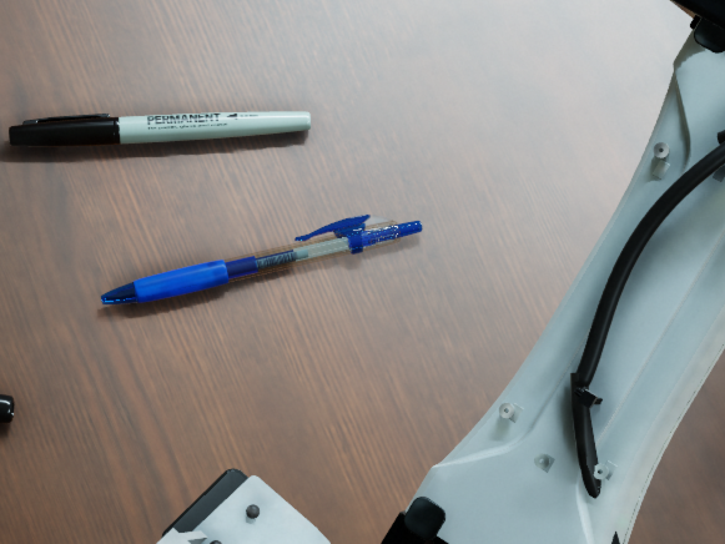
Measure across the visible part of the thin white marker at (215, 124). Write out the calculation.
Actual size: about 8.6 cm
Endpoints: (119, 130), (310, 120)
Size in the image = sqrt((310 - 119)^2 + (130 - 120)^2) = 191 px
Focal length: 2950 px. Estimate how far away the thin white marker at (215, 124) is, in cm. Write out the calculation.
Distance from the camera = focal length * actual size / size in the image = 2950 * 8.6 / 191 = 132.8 cm
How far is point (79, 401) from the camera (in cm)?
128.8
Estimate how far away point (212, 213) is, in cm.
132.9
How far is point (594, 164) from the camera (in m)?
1.348
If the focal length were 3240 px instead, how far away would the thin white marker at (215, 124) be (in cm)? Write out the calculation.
Distance from the camera = focal length * actual size / size in the image = 3240 * 8.6 / 191 = 145.9 cm
